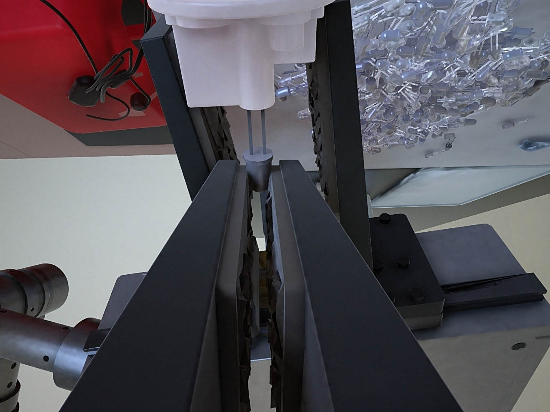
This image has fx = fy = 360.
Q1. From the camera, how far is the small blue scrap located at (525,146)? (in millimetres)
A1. 348 millimeters

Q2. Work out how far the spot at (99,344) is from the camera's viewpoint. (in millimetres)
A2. 120 millimeters

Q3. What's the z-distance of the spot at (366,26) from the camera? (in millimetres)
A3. 171 millimeters

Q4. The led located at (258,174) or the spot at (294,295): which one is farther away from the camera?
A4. The led located at (258,174)

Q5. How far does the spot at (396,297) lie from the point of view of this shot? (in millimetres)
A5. 104 millimeters

